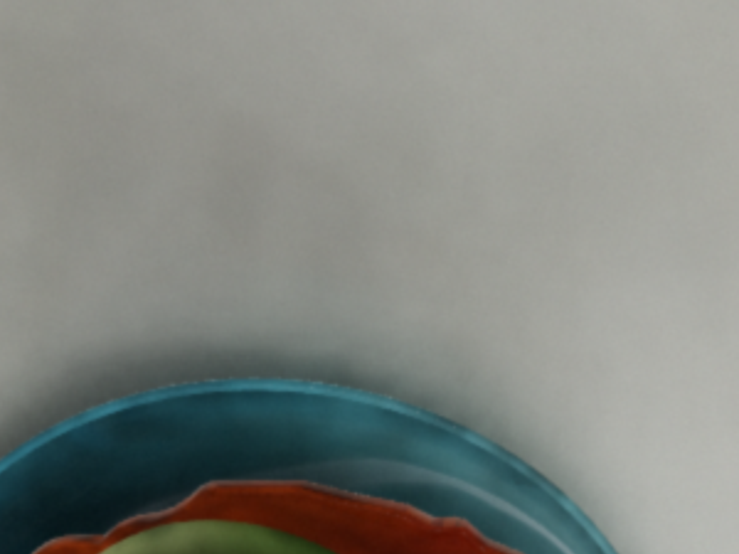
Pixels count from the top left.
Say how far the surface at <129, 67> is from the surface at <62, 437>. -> Approx. 4 centimetres
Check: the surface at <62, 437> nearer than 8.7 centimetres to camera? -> No
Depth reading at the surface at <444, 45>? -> Approx. 22 centimetres
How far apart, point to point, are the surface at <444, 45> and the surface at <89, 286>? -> Approx. 5 centimetres
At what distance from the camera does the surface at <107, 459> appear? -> Approx. 21 centimetres
